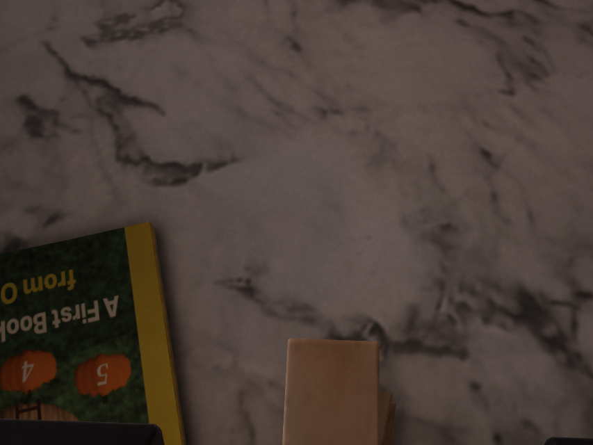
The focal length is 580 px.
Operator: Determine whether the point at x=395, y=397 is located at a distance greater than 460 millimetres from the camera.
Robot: No
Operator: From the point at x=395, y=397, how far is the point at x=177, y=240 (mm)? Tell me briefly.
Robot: Somewhere around 111 millimetres.
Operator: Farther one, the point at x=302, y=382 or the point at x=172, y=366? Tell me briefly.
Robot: That's the point at x=172, y=366.
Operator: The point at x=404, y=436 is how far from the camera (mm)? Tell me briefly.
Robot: Its depth is about 218 millimetres.
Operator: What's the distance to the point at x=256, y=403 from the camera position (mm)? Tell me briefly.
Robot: Looks like 225 millimetres.
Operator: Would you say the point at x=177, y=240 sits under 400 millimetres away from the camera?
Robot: Yes
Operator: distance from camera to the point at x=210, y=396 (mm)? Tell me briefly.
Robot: Around 227 millimetres.
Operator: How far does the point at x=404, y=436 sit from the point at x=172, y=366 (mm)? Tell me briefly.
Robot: Around 93 millimetres.
